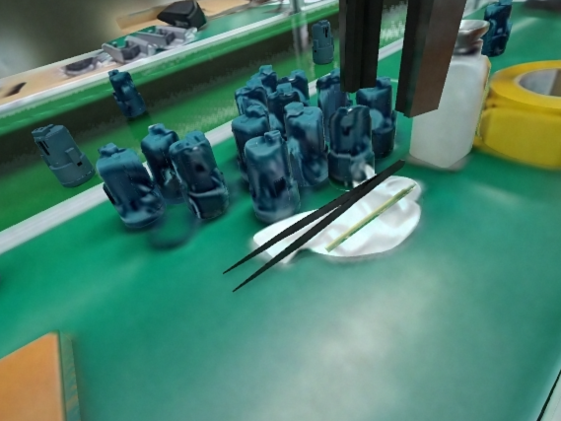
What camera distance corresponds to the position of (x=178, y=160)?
0.276m

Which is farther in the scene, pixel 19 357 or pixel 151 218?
pixel 151 218

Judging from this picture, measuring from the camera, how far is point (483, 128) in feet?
1.120

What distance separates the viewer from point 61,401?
0.601 ft

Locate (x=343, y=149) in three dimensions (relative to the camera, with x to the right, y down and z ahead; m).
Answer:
(0.056, -0.055, 0.285)

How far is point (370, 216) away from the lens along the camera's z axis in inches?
9.89

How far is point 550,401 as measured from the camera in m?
0.204

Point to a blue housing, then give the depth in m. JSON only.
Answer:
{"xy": [351, 165], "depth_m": 0.293}

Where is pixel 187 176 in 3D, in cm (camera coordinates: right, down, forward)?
(-8.3, -3.0, 28.7)

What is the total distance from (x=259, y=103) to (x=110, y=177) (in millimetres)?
183

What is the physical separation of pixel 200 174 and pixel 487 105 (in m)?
0.298

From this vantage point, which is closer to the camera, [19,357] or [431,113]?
[19,357]

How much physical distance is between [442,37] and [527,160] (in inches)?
8.89

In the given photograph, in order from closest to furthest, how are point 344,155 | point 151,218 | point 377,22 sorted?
1. point 377,22
2. point 344,155
3. point 151,218

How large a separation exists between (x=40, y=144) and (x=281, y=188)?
31.1cm

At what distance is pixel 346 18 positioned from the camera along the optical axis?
0.190 meters

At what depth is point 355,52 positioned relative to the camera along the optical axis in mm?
196

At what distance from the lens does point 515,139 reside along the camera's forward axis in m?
0.307

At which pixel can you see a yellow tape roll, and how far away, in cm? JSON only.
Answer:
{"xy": [554, 98], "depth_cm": 28.5}
